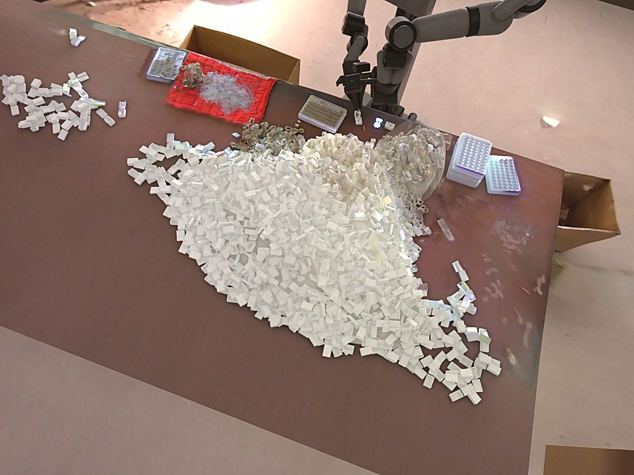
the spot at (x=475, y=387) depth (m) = 1.01
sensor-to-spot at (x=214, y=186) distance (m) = 1.12
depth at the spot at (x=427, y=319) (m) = 1.05
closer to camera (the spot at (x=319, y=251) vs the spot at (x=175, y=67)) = spot at (x=319, y=251)
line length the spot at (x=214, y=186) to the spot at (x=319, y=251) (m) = 0.34
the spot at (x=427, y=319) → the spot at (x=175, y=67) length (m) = 1.11
